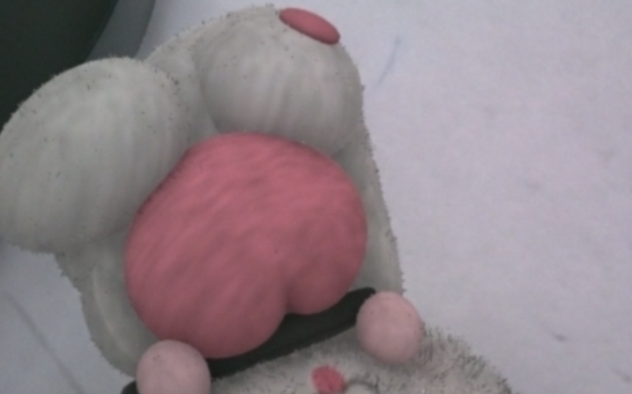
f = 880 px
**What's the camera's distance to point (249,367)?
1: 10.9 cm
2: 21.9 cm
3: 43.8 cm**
1

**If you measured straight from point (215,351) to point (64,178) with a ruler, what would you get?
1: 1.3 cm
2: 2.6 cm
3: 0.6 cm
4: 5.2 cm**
2

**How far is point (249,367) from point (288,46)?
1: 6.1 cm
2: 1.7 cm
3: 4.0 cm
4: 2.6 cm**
3

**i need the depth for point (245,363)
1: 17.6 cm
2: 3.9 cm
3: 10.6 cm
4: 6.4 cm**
3

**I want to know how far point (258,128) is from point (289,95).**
0.6 cm

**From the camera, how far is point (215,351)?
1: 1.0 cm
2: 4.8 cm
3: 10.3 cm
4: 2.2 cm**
3

